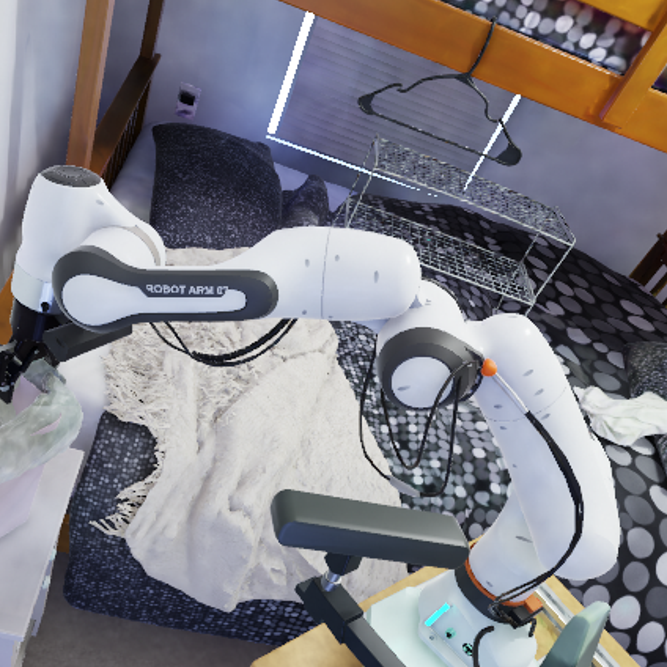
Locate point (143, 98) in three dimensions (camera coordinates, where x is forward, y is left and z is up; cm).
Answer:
(241.3, 66.7, 77.3)

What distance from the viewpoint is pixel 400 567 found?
1.438 metres

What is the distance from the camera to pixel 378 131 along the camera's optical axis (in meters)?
2.644

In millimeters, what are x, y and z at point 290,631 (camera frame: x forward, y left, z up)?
(1488, 106, -697)

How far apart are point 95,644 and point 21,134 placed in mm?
1270

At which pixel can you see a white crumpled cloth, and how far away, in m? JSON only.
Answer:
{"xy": [620, 422], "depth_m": 1.827}

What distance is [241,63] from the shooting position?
249.8cm

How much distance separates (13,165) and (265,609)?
3.883 feet

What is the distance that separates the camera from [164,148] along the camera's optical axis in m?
2.018

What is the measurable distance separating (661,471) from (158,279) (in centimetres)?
152.0

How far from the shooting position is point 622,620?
62.05 inches

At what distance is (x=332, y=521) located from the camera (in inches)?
21.16

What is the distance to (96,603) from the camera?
1.376 meters

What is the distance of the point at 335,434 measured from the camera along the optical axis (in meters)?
1.467
